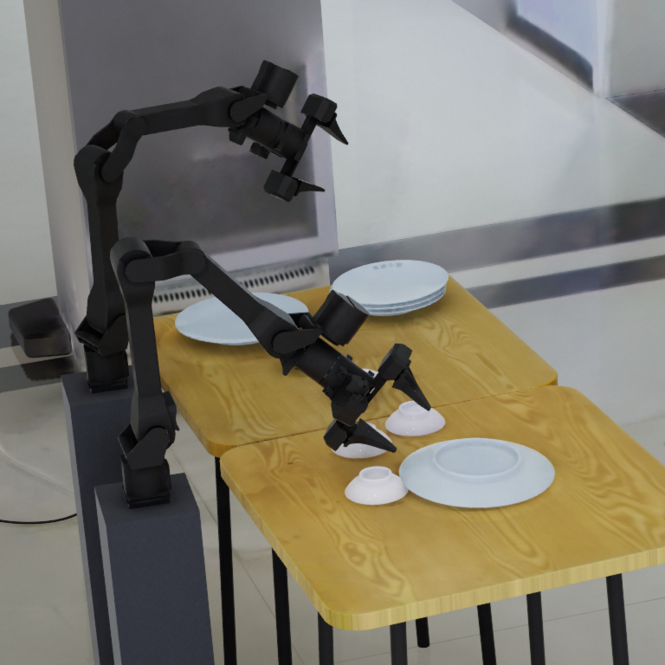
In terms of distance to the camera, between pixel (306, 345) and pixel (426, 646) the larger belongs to pixel (426, 646).
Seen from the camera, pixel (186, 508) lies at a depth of 3.75 m.
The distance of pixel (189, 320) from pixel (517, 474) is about 0.88 m.
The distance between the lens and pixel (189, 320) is 4.40 m.
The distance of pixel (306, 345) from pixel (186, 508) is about 0.30 m.
